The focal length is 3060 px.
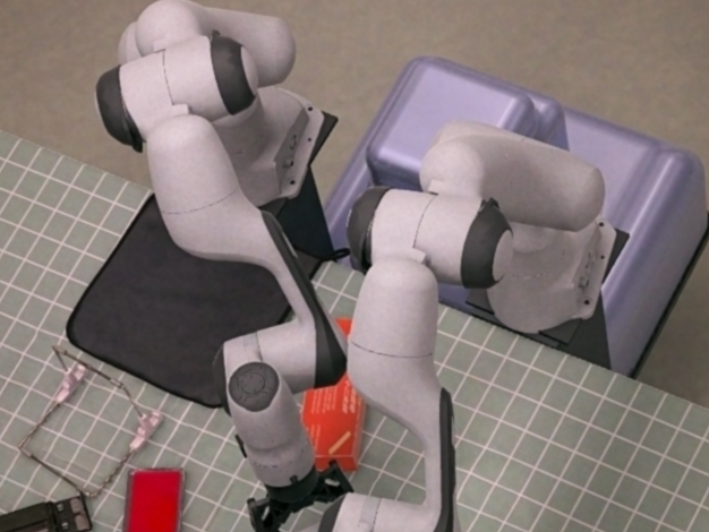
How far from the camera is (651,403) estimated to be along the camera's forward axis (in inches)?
173.78

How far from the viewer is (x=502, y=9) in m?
5.666

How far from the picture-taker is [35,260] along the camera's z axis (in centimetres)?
467.0

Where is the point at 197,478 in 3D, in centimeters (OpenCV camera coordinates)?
(-22.8, 30.9, 445.1)

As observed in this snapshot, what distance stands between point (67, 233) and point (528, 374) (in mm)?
756

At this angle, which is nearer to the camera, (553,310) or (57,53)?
(553,310)

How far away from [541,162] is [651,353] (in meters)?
1.203

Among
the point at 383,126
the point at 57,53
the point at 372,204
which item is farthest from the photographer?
the point at 57,53

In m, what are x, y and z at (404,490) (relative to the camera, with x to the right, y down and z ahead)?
(0.072, 0.323, 4.396)

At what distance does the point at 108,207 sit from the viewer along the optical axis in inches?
185.04

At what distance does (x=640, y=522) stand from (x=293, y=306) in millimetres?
620

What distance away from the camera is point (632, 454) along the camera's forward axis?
4.378 meters

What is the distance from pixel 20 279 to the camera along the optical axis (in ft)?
15.281

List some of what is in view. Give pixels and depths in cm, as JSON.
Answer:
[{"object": "wire rack stand", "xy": [144, 429], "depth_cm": 447.8}, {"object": "black folded stand", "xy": [11, 531], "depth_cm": 442.8}]

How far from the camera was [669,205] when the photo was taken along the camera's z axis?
4978mm

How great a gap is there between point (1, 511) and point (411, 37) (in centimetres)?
155.5

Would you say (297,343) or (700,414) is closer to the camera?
(297,343)

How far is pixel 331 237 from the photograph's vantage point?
501.6 cm
